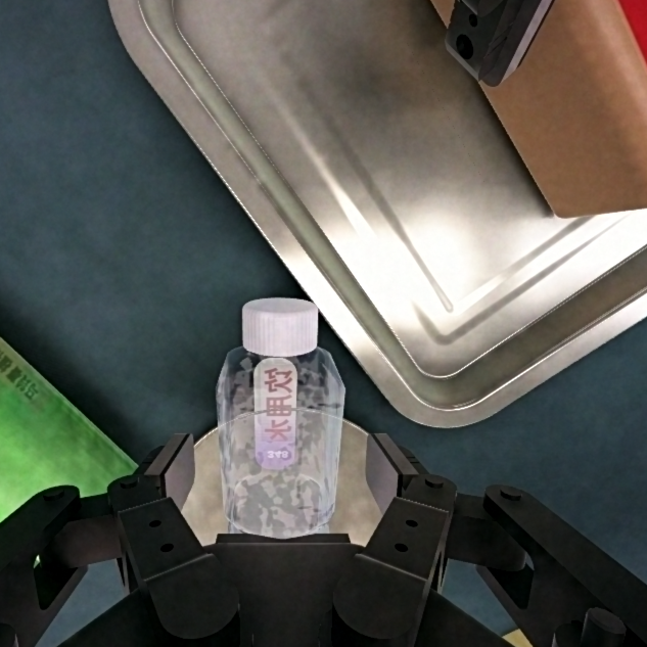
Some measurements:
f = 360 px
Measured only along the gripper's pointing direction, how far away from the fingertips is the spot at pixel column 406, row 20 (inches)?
1.1in
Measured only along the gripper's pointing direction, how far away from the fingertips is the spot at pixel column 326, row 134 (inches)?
1.2in
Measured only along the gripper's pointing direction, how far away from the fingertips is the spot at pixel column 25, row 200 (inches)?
1.4in
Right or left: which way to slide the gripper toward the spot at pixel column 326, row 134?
right
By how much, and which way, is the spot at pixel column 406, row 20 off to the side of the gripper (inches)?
right by 1.9in
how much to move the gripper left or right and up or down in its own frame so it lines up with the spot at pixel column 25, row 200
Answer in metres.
left by 0.116m; up by 0.107m
